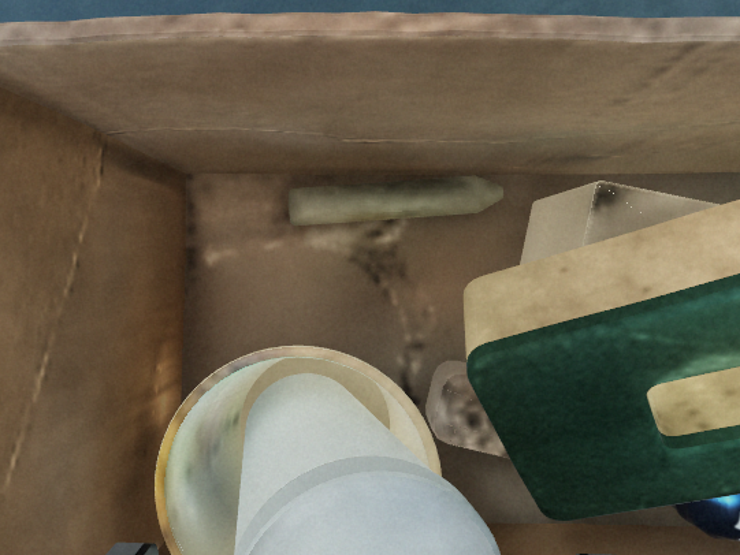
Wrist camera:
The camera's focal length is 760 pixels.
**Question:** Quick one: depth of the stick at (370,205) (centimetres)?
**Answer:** 25.2

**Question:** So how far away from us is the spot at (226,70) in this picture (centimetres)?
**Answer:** 12.9

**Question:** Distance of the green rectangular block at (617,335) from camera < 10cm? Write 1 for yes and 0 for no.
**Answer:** 0

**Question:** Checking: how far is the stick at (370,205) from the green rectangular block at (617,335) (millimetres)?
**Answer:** 109

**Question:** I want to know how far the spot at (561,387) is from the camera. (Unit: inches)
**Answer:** 6.9

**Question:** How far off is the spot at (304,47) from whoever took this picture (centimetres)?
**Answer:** 11.8

